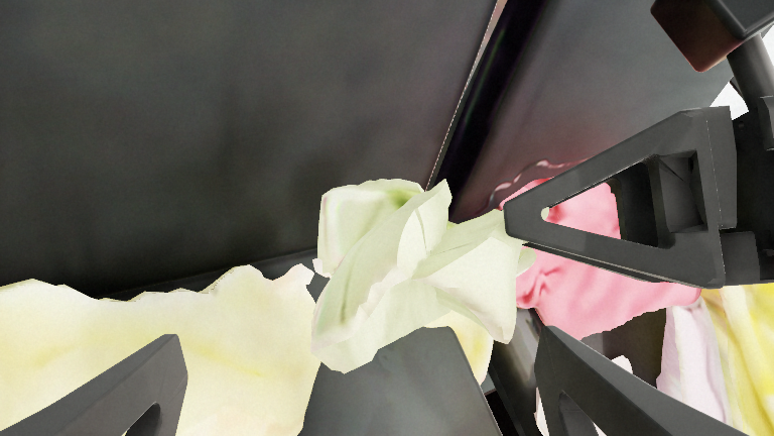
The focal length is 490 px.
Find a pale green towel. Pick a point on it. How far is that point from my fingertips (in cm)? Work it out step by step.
Where the fingertips would meet: pixel (362, 350), depth ≈ 11.5 cm
Pale green towel: pixel (379, 266), depth ≈ 19.7 cm
Forward = object depth - fingertip depth = 19.7 - 11.5 = 8.2 cm
Right of the fingertips ≈ 0.3 cm
Down from the fingertips ≈ -1.1 cm
Distance = sqrt(forward^2 + right^2 + down^2) = sqrt(8.2^2 + 0.3^2 + (-1.1)^2) = 8.3 cm
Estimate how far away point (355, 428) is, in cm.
38.5
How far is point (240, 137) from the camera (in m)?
0.34
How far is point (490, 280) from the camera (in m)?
0.20
